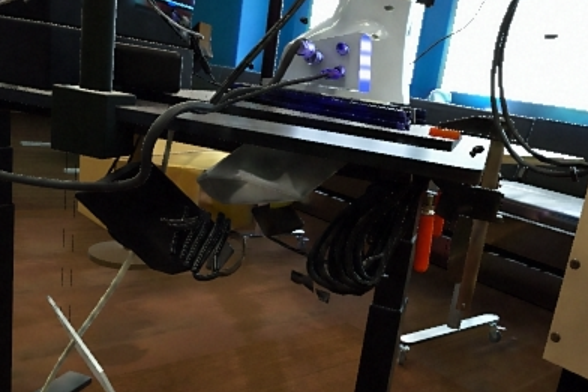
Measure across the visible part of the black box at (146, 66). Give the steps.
Physical size ≈ 4.9 cm
Edges: (144, 89), (149, 48)
Apparent size = √((149 − 144)² + (89 − 48)²) = 41 px
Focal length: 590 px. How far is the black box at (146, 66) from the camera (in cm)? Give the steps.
Distance from the camera = focal length × physical size ÷ apparent size = 590 × 4.9 ÷ 41 = 70.5 cm
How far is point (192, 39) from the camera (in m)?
1.035
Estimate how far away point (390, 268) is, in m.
0.892
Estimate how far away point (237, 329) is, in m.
2.079
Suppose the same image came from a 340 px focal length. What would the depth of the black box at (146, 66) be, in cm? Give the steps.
Distance from the camera = focal length × physical size ÷ apparent size = 340 × 4.9 ÷ 41 = 40.6 cm
